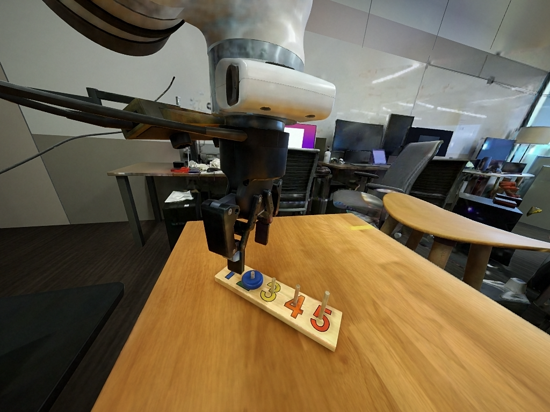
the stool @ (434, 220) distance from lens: 0.585 m
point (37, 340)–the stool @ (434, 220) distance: 0.943 m
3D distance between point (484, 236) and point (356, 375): 0.570 m
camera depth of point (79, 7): 0.113 m
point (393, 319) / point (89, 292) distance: 0.488 m
